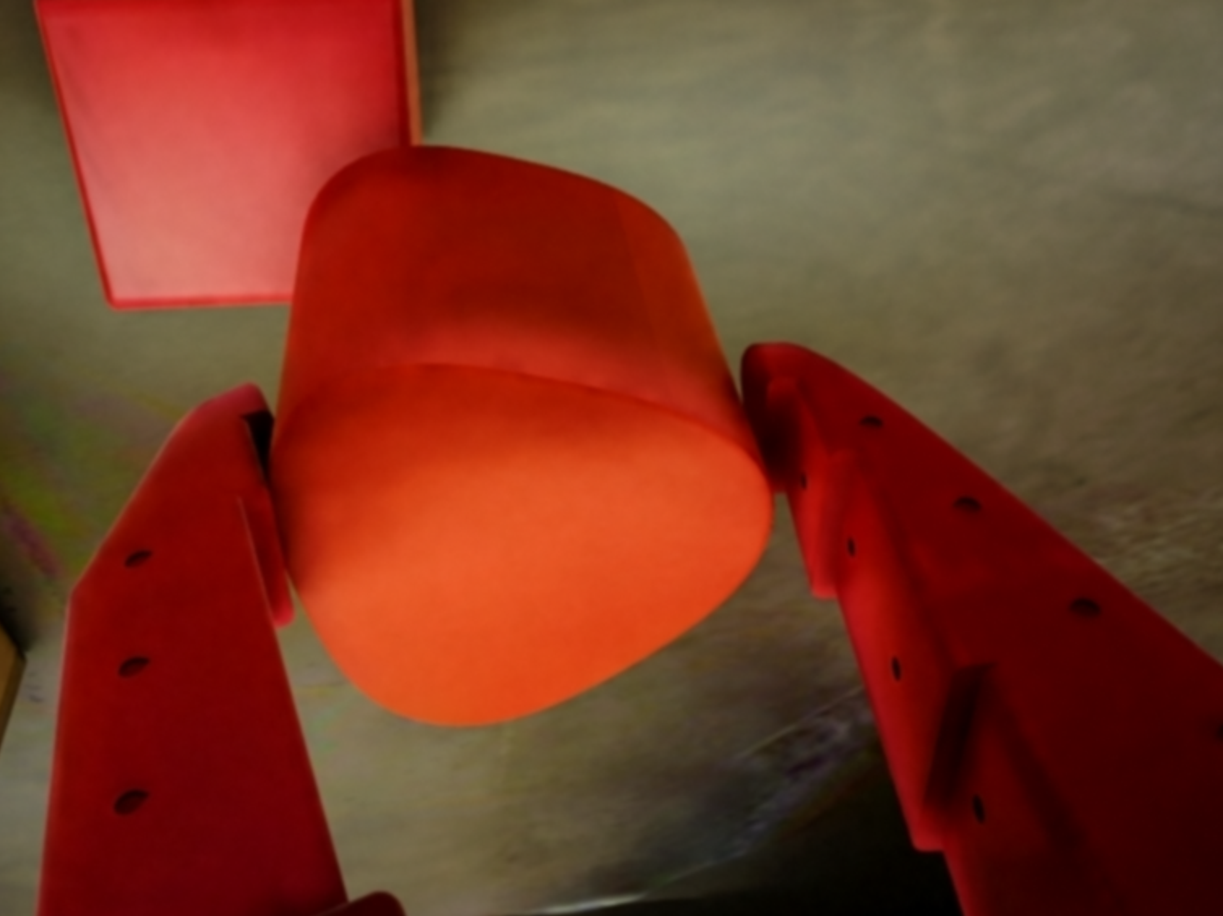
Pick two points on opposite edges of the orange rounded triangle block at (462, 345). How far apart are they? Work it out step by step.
True size: about 4.8 cm
Edge pixels: (391, 147), (587, 688)
Size in the image = sqrt((587 - 391)^2 + (688 - 147)^2) = 575 px
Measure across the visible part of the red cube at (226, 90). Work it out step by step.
True size: about 3.6 cm
Edge pixels: (58, 101), (418, 78)
Size in the image = sqrt((418 - 58)^2 + (101 - 78)^2) = 361 px
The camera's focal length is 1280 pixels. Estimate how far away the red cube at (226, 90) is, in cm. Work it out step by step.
Depth = focal length * true size / size in the image = 1280 * 3.6 / 361 = 12.8 cm
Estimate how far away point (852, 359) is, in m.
0.201
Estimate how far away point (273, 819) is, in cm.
6.5
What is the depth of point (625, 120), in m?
0.176
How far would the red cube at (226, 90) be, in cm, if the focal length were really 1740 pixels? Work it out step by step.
Depth = focal length * true size / size in the image = 1740 * 3.6 / 361 = 17.4 cm
